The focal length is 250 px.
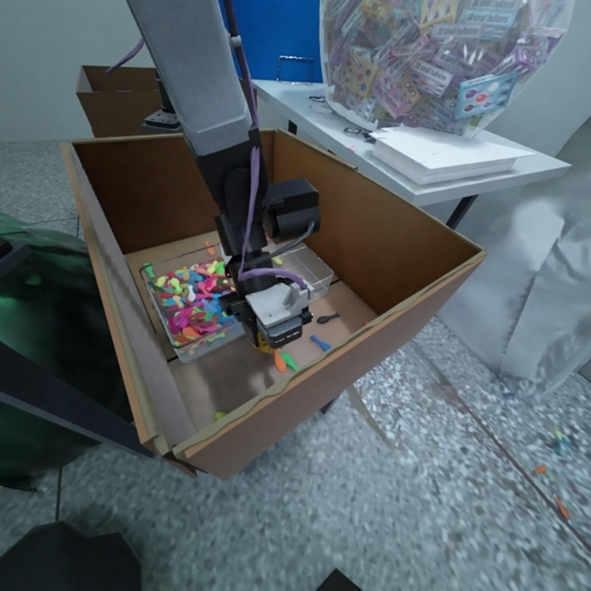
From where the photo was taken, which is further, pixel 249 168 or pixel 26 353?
pixel 26 353

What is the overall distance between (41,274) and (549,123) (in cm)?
162.8

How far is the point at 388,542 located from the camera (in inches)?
25.10

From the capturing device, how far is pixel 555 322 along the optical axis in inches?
31.00

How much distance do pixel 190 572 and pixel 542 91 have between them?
181.9 cm

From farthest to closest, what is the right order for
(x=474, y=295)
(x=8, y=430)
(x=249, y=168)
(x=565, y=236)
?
(x=474, y=295) > (x=565, y=236) > (x=8, y=430) > (x=249, y=168)

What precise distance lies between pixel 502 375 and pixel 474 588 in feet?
2.119

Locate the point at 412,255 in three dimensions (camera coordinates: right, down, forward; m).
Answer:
(0.178, -0.060, 0.374)

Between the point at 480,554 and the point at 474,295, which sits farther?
the point at 474,295

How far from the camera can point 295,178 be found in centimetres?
53.9

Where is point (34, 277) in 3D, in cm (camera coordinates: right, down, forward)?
(-54.3, -3.8, 51.4)

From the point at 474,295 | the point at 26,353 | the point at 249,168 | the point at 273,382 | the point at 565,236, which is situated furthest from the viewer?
the point at 474,295

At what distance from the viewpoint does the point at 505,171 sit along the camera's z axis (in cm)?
59.6

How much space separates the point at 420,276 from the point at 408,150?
0.977 feet

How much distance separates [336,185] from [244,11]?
2.925 ft

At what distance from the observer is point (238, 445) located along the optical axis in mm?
186

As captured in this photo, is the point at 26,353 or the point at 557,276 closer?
the point at 26,353

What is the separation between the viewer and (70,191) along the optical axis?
4.961 ft

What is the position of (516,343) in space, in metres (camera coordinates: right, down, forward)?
(0.788, 0.171, 0.881)

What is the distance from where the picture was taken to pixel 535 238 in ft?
2.617

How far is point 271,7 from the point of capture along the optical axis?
2.806ft

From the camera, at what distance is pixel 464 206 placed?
2.982 feet

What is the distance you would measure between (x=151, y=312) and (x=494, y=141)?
104.5cm
